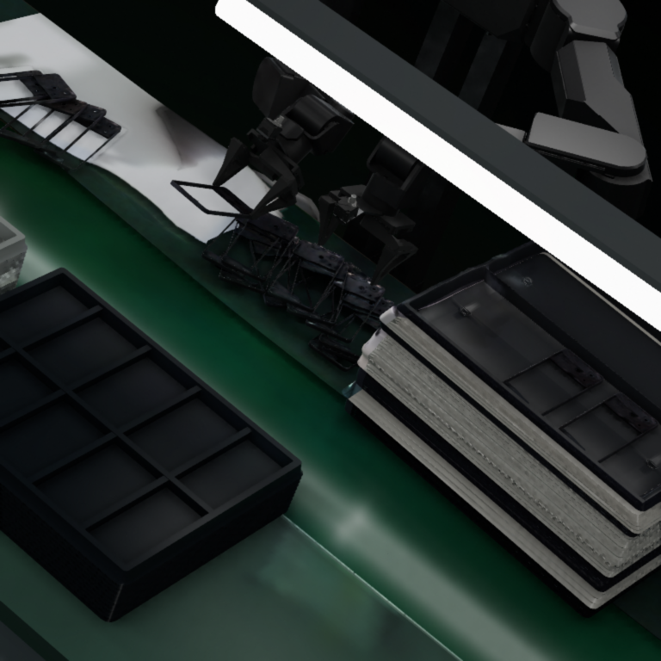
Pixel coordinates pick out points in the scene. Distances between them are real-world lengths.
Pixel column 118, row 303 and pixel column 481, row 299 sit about 55cm from each other.
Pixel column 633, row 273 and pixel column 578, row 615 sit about 162cm from each other.
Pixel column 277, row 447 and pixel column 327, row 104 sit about 62cm from each other.
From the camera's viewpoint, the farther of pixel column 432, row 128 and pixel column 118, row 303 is pixel column 118, row 303.
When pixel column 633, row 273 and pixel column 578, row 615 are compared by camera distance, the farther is pixel column 578, row 615.
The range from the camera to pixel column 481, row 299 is 346cm.
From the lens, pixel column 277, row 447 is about 323cm away.
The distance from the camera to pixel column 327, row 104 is 357cm.
